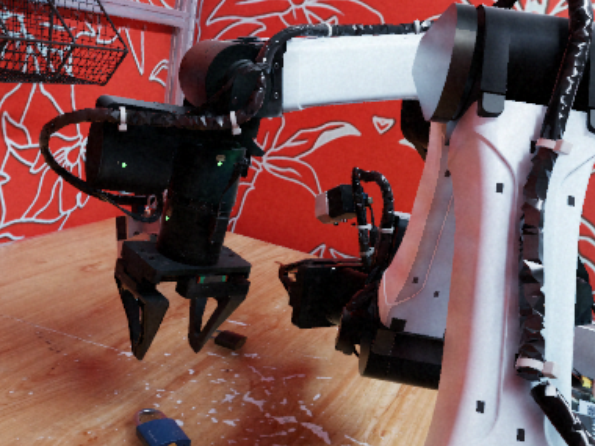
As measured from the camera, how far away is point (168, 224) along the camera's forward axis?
0.533m

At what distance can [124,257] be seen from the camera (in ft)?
1.777

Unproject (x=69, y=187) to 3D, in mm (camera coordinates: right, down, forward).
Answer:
(-405, -64, 1109)

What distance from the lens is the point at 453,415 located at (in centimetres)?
28.6

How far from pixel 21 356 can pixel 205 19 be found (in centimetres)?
84.5

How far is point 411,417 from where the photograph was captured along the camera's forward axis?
677mm

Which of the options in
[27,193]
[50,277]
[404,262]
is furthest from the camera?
[27,193]

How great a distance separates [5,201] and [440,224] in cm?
77.3

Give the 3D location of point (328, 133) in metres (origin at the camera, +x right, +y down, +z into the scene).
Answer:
(0.056, -0.168, 1.223)

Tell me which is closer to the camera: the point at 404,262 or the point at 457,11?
the point at 457,11

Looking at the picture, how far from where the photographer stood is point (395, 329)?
1.601 ft

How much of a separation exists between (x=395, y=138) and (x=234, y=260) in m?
0.672

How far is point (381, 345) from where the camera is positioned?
0.495 metres

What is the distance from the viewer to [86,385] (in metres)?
0.620

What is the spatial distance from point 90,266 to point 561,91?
76.9 centimetres

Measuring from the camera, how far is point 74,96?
42.17 inches

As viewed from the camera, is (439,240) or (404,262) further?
(404,262)
